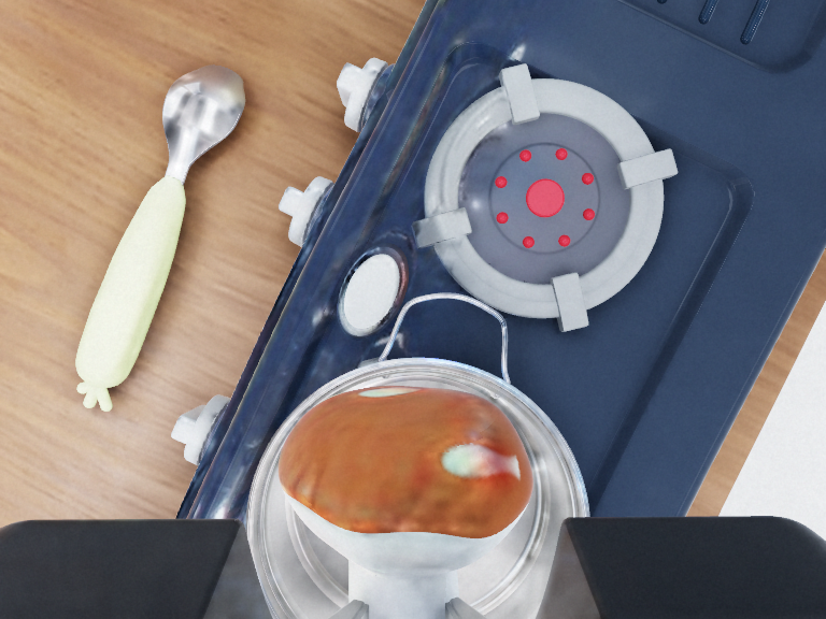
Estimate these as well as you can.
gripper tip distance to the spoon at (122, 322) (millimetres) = 161
